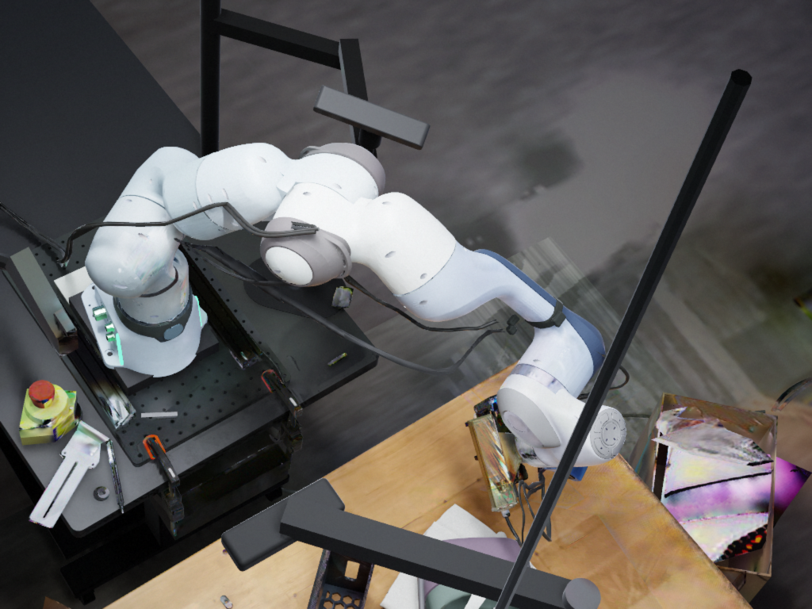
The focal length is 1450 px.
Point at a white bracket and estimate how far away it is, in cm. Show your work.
Pixel: (88, 441)
Endpoints: (38, 523), (96, 430)
Size in the image = sqrt((96 - 38)^2 + (523 - 430)^2) = 110 px
True size: about 17.2 cm
Depth = focal length * true size / size in the image = 1450 * 17.2 / 110 = 226.7 cm
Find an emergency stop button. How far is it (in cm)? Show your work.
Pixel: (45, 419)
Endpoints: (46, 443), (58, 386)
Size in the image = sqrt((58 - 46)^2 + (443 - 386)^2) = 58 px
True size: about 9.5 cm
Depth = focal length * true size / size in the image = 1450 * 9.5 / 58 = 237.5 cm
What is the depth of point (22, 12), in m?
2.84
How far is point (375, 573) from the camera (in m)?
2.25
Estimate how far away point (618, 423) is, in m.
1.99
